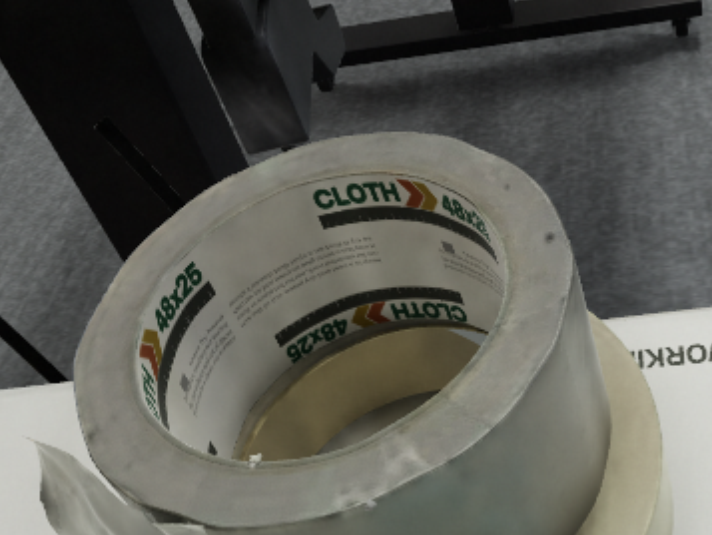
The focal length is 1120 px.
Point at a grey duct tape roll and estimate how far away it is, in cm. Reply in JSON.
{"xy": [182, 384], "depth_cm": 24.2}
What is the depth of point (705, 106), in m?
1.491
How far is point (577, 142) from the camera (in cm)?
150.4
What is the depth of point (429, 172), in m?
0.239
